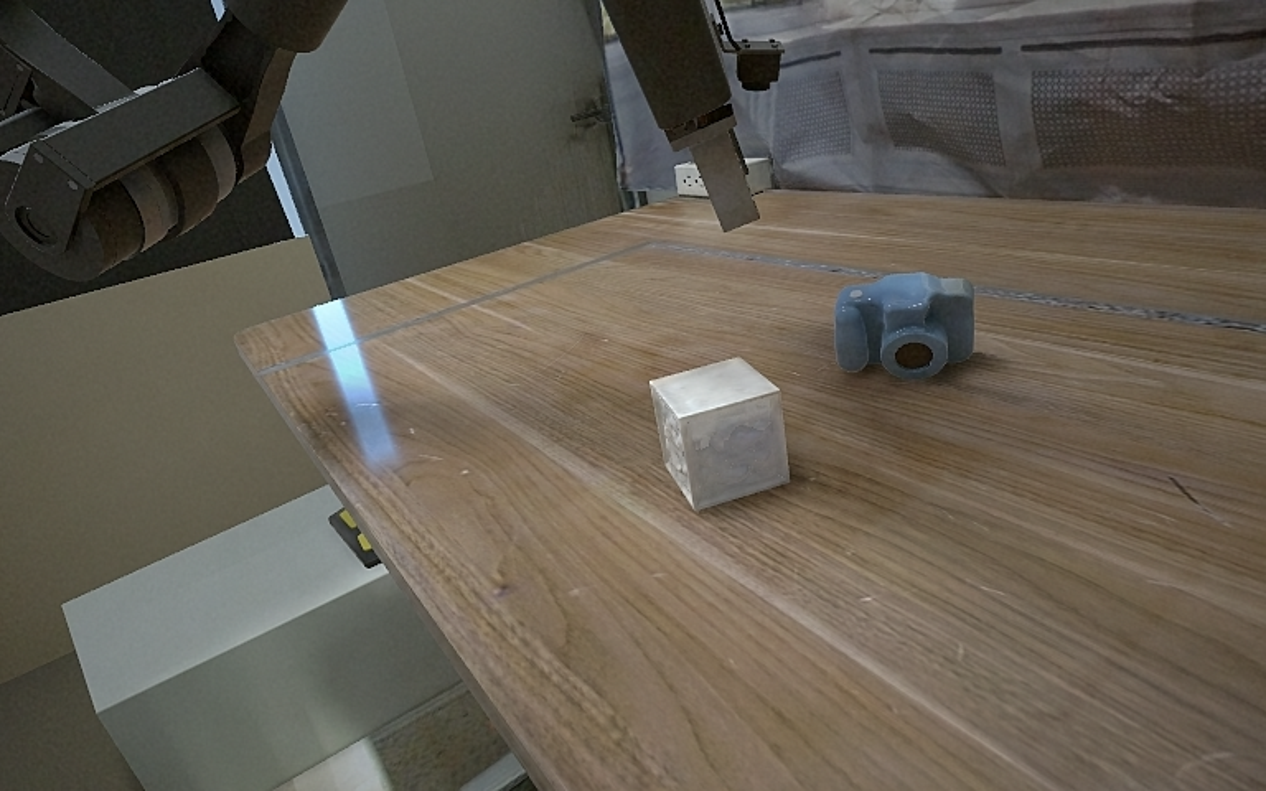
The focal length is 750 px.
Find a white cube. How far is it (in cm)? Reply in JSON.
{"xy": [693, 412], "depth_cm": 35.2}
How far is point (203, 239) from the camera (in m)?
1.835
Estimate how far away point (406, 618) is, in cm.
141.8
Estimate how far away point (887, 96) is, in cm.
88.1
